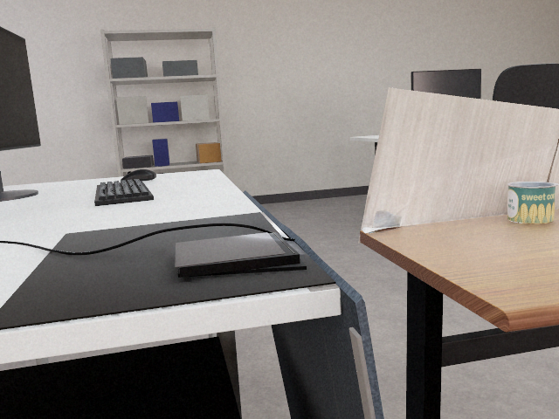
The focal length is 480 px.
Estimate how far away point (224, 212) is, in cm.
90.3
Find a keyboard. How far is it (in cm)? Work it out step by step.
Position in the image: (112, 190)
Edges: (95, 194), (148, 188)
Apparent size = √((148 − 95)² + (194 − 188)²) = 53 px
Actual size ≈ 13.0 cm
Depth = focal length × actual size / apparent size = 480 × 13.0 / 53 = 117.7 cm
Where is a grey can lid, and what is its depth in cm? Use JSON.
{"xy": [511, 184], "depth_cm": 75.8}
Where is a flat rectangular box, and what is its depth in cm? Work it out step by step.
Position in the image: (261, 254)
Edges: (175, 257), (295, 250)
Apparent size = √((295 − 175)² + (257 − 250)²) = 120 px
Actual size ≈ 13.5 cm
Depth = focal length × actual size / apparent size = 480 × 13.5 / 120 = 54.0 cm
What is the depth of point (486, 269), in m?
0.53
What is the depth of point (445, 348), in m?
0.70
